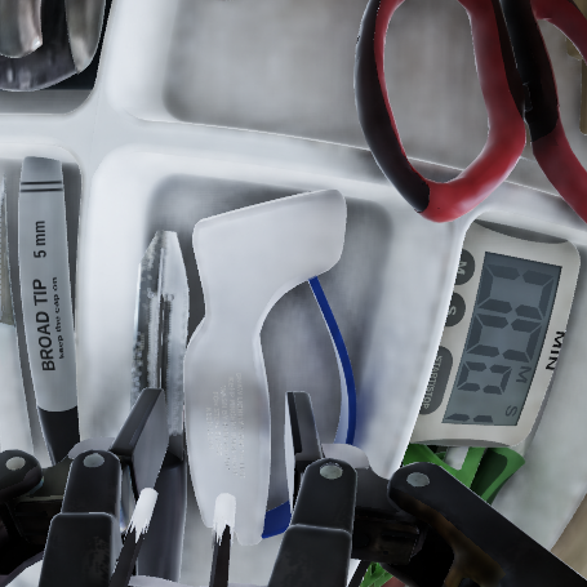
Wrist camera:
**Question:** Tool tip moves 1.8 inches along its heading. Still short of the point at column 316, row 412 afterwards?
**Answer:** no

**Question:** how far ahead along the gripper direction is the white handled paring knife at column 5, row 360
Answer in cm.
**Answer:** 1.4 centimeters ahead.

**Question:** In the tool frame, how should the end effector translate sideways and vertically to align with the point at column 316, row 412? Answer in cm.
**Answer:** The gripper should go 3.2 centimeters right and 1.1 centimeters down.

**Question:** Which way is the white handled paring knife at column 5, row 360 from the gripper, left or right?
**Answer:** Left for the white handled paring knife at column 5, row 360.

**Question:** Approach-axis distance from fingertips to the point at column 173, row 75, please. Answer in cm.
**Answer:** Estimated 1.6 centimeters.

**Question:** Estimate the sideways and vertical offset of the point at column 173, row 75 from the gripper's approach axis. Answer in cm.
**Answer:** Go 1.8 centimeters left and 11.0 centimeters up.

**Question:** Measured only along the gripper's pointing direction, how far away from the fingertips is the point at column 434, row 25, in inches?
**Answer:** 0.7 inches ahead.

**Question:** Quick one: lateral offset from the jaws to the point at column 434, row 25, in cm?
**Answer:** 7.2 centimeters right or so.

